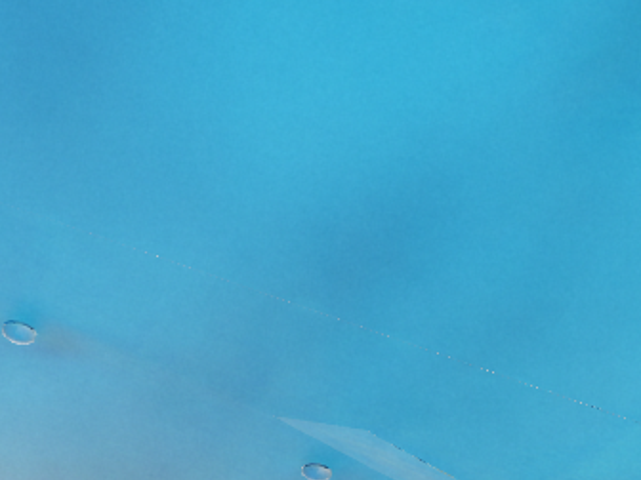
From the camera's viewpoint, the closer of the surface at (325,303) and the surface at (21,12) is the surface at (21,12).
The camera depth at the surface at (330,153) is 17.0 centimeters.
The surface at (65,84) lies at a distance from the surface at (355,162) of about 4.5 centimeters.
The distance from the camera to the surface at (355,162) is 17.1 centimeters.
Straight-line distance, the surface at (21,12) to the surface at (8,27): 0.4 centimeters.
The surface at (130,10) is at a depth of 15.4 centimeters.
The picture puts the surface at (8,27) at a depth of 16.1 centimeters.
